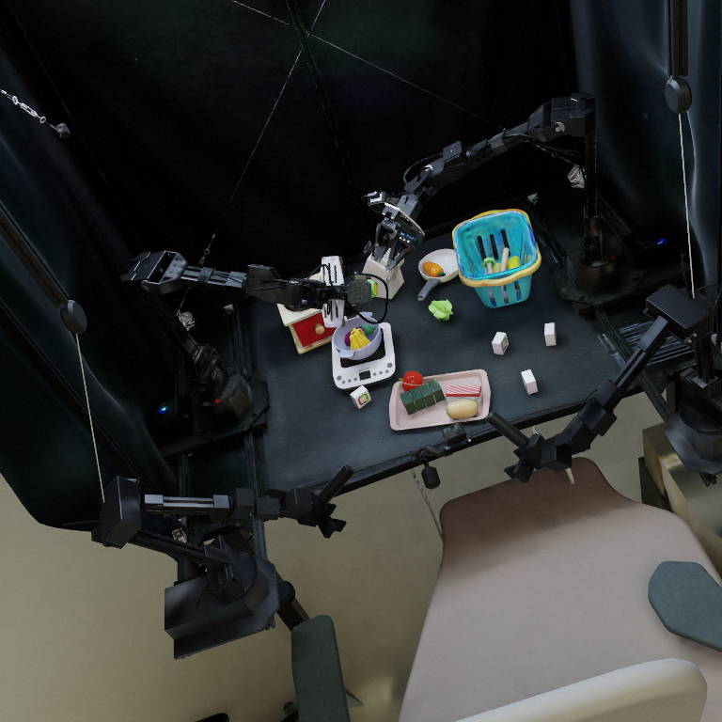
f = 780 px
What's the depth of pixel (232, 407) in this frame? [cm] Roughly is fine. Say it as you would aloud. one hundred eighty-two centimetres
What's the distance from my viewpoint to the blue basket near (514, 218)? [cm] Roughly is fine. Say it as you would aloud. one hundred ninety-five centimetres
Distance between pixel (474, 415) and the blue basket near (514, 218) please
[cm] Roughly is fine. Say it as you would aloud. fifty-seven centimetres
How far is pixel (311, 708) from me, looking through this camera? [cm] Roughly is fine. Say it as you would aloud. one hundred forty-two centimetres
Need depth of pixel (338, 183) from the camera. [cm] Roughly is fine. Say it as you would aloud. two hundred five centimetres
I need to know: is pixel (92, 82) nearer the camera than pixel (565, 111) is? no
